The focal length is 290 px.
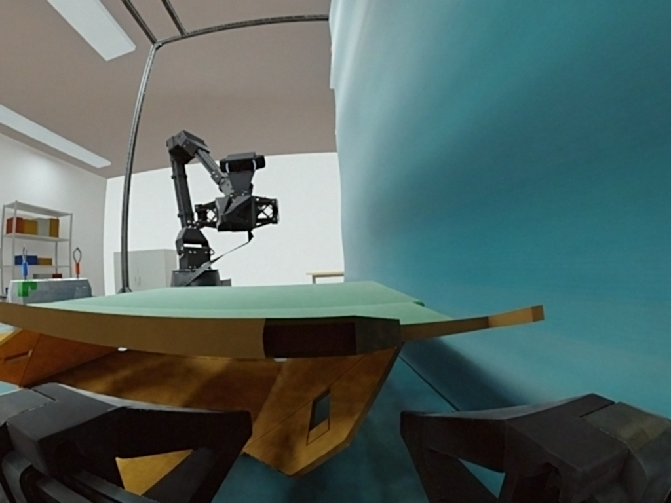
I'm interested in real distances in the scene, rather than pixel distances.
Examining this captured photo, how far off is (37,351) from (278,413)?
0.195 meters

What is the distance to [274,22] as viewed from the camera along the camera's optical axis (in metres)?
0.834

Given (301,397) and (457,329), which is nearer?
(457,329)

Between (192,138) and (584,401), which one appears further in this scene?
(192,138)

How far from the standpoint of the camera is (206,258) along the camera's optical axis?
0.684 meters

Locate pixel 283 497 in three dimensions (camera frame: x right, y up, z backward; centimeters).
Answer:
(-2.2, -10.6, -9.2)

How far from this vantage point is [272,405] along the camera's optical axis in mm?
161

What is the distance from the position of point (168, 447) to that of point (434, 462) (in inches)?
3.05

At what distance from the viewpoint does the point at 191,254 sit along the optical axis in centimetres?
63.1

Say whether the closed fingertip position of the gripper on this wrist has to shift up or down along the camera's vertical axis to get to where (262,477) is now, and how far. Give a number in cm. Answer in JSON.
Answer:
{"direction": "down", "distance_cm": 4.0}

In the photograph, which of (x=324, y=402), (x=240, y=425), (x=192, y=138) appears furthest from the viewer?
(x=192, y=138)

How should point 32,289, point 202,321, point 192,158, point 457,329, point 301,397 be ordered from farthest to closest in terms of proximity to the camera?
1. point 192,158
2. point 32,289
3. point 301,397
4. point 457,329
5. point 202,321

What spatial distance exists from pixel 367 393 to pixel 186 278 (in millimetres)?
621

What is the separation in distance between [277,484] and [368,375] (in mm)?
71

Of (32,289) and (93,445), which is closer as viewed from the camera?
(93,445)

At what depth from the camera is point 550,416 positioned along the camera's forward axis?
36mm

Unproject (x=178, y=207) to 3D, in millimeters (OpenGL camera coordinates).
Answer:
(-401, 111, -663)

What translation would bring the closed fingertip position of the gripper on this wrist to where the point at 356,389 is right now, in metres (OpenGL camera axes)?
(0.012, 0.016, -0.002)

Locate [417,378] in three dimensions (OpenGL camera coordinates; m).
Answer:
(0.069, -0.107, -0.221)

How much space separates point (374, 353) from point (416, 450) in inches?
1.80

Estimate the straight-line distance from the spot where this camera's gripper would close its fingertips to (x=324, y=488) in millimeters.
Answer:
38

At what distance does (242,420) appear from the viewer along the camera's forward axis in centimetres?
9.4

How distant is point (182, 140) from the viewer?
0.633 metres

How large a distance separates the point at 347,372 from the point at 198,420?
7.2cm

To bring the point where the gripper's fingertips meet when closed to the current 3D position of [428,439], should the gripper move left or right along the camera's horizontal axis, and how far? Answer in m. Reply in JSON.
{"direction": "right", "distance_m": 0.033}

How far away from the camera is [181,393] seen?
0.187 meters

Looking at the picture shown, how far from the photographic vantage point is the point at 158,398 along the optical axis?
173 mm
